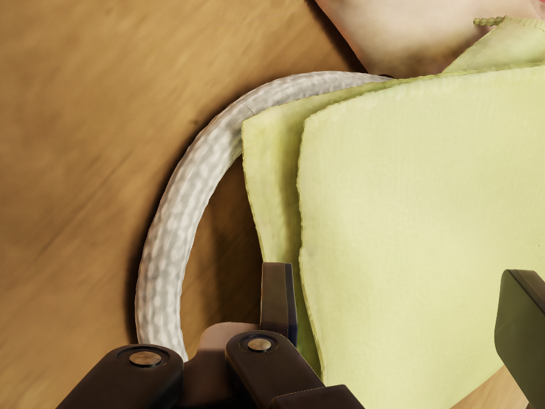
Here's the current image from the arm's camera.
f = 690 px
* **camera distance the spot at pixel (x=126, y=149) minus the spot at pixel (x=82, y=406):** 9.1 cm
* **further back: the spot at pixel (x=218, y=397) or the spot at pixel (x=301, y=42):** the spot at pixel (x=301, y=42)
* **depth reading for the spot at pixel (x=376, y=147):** 20.1 cm
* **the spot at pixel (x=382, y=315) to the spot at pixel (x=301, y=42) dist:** 9.5 cm
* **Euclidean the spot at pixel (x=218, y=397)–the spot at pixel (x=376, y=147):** 10.5 cm
